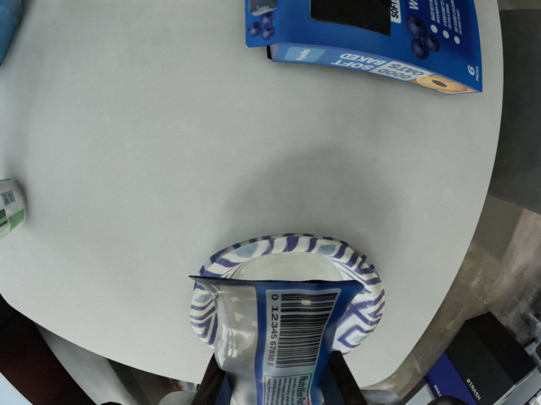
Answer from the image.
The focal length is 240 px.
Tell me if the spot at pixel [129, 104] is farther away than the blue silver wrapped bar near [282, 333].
Yes.
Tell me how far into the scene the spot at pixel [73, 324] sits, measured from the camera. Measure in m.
0.231 m or so.
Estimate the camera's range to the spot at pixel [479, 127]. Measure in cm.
About 15.5 cm.
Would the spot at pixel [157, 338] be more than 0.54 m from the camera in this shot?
No.
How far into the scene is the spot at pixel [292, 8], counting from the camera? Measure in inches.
The depth is 3.8 in.
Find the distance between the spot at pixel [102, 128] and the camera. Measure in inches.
That's 6.0 in.
